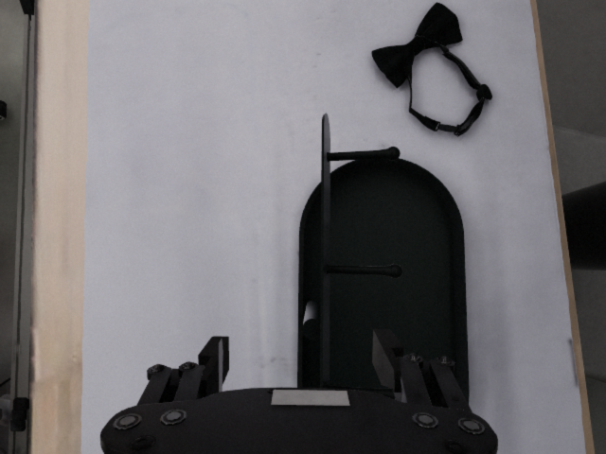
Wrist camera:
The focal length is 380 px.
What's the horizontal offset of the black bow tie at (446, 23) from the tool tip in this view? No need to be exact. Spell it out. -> Six inches right
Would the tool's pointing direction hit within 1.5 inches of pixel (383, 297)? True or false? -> False
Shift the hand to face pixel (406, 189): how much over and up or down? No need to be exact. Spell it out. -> Four inches right and three inches up
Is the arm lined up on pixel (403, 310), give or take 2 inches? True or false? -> False
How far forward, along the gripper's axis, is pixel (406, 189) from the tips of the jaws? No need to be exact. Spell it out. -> Ten inches
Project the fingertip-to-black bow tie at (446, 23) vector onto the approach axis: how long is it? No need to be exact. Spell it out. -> Ten inches
